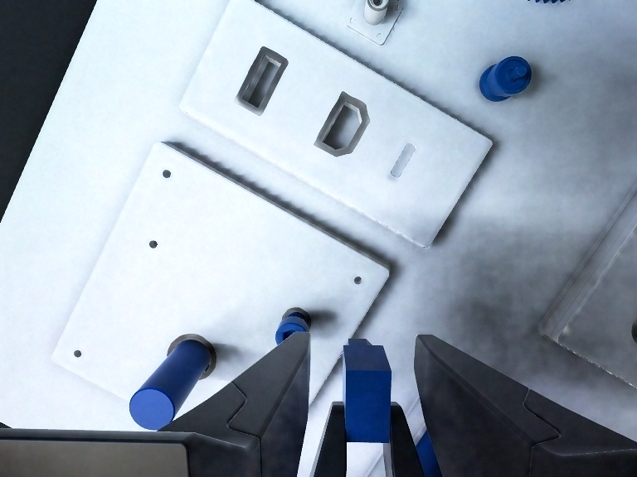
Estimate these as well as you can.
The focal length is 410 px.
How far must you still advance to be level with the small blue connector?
2.7 inches.
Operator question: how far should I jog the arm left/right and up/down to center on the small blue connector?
2.5 inches right, then 3.0 inches up.
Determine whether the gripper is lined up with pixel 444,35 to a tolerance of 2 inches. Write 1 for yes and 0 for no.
0
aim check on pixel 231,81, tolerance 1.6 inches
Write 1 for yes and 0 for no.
0
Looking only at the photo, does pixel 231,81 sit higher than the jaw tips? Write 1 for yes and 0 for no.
1.
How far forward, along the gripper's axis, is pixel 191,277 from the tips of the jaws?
2.6 inches.
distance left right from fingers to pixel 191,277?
2.6 inches left.
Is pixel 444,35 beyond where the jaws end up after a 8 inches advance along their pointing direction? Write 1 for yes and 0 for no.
0
